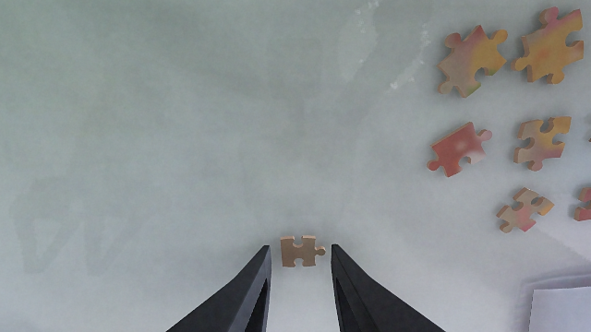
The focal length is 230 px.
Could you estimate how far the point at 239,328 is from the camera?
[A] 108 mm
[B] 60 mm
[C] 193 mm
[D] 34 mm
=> [B] 60 mm
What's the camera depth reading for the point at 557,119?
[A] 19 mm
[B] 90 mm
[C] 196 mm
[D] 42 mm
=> [B] 90 mm
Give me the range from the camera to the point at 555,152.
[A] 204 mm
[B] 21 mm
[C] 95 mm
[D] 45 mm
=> [C] 95 mm
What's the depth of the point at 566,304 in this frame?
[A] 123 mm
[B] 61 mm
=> [A] 123 mm
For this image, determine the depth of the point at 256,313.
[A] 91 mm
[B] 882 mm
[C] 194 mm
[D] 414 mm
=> [A] 91 mm
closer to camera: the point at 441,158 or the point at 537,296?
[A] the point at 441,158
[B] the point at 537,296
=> [A] the point at 441,158
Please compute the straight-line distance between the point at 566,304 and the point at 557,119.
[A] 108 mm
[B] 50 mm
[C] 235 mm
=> [A] 108 mm
